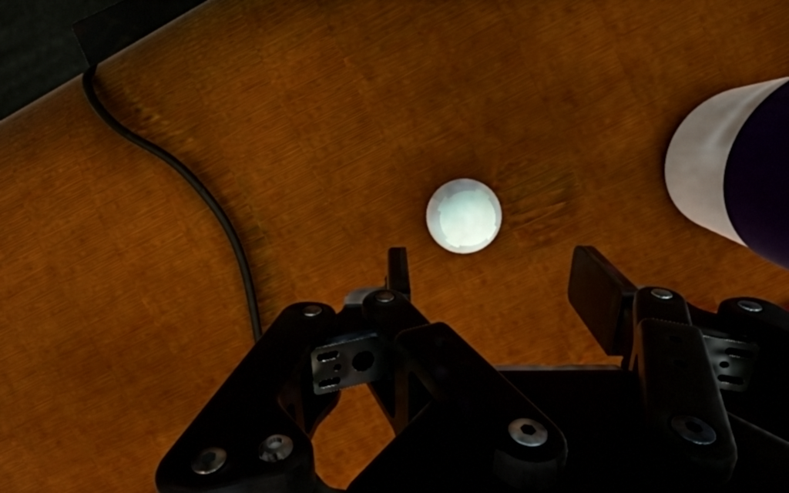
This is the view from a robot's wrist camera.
Q1. Along the approach vector, what's the offset from the TCP to the lamp power cord? (Unit: mm) Answer in JSON.
A1. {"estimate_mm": 82}

Q2. Sideways move to line up with the lamp power cord, please. (Unit: mm) Answer in JSON. Count right as positive.
A2. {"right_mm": -125}

Q3. In the approach direction, what's the distance between the fingertips and point x=763, y=80? (Unit: mm) Answer in JSON.
A3. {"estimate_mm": 93}

Q4. For the hand to aim right at point x=279, y=130, up or down according to its camera? Answer in JSON.
A4. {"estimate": "up"}

Q5. Can you tell me how I should move the hand, sideways, vertically and forward or back, to get to point x=414, y=33? (Unit: mm) Answer in JSON. Use signs: + is right and down and forward.
A5. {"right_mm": -25, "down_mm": -84, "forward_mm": 117}

Q6. I'm trying to aim at point x=763, y=80 — tell me the sideways and up/down shift. (Unit: mm) Answer in JSON. Use signs: + is right and down.
A6. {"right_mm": 150, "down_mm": -61}

Q7. How far does point x=279, y=130 sit to either side of the jaws? (Unit: mm) Answer in JSON. Use signs: + is right.
A7. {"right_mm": -99}

